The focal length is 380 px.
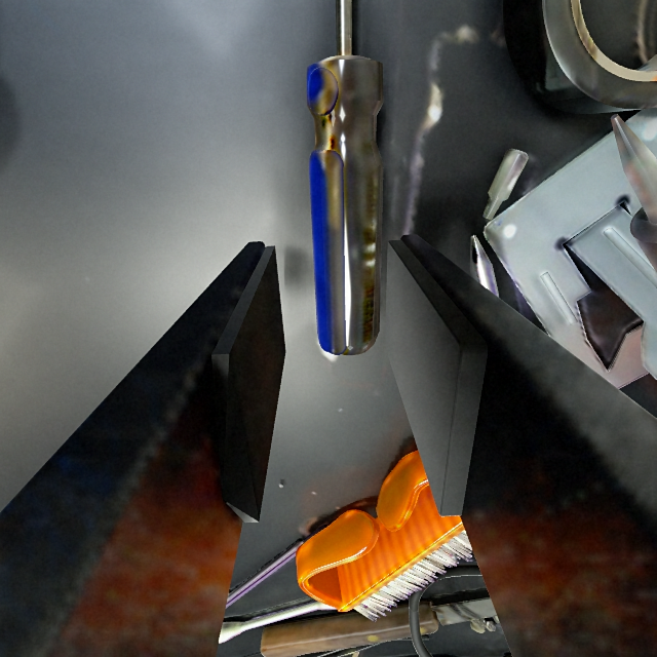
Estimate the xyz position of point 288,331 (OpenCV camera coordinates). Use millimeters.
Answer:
(-13, 1, 125)

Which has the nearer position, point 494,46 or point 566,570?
point 566,570

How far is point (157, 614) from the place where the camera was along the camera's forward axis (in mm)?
28

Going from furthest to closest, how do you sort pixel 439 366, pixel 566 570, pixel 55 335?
pixel 55 335 > pixel 439 366 > pixel 566 570

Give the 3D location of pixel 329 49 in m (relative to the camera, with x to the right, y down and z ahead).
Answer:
(0.000, -0.067, 0.092)

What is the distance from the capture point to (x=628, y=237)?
0.337ft

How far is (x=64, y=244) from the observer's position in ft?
0.366

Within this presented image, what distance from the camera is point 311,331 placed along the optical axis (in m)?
0.125

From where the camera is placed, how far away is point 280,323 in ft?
0.302

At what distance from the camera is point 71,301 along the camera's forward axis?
0.119 m

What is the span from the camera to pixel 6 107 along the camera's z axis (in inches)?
3.79

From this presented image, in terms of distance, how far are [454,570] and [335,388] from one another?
10.1cm

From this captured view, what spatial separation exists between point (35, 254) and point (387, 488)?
5.54 inches

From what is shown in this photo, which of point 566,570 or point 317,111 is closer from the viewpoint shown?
point 566,570

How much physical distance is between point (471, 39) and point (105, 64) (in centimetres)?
8.8

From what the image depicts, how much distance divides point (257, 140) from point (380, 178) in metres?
0.035

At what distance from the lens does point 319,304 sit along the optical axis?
10.5 centimetres
